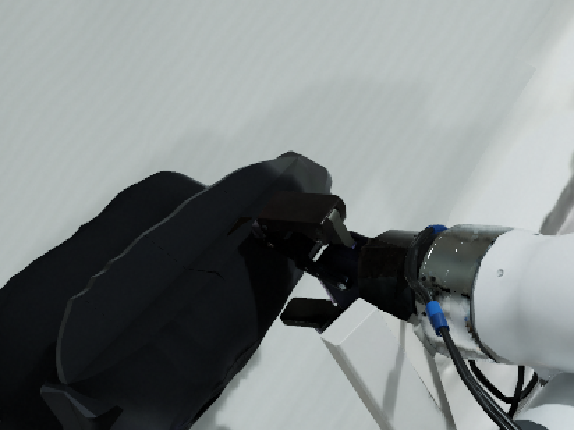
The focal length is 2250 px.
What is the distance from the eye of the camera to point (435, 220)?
183.8 cm

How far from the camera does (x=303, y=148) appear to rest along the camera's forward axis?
74.29 inches

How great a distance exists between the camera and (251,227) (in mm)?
1534

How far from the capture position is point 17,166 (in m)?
1.877

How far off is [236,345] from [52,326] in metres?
0.150

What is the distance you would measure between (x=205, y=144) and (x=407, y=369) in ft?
1.652

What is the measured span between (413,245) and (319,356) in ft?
1.074

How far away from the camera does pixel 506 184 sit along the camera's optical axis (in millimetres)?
1845

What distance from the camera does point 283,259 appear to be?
1561 mm

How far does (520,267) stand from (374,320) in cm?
9.7

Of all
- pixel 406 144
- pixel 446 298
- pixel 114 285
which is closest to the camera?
pixel 446 298

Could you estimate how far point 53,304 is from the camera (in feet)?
5.305

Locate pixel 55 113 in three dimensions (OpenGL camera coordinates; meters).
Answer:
(-0.197, 0.086, -1.915)

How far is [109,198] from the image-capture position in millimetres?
1858

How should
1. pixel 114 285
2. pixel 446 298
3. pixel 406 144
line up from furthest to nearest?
pixel 406 144, pixel 114 285, pixel 446 298

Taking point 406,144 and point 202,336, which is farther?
point 406,144

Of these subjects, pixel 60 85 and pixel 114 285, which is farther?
pixel 60 85

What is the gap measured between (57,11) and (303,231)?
0.572 m

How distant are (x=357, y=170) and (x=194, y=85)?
0.167m

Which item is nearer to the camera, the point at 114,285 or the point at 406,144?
the point at 114,285

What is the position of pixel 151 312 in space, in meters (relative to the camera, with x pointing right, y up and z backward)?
(-0.092, -0.066, -1.522)

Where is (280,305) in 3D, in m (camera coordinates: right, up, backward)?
(-0.004, -0.063, -1.572)

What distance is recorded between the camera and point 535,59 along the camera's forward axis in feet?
6.336
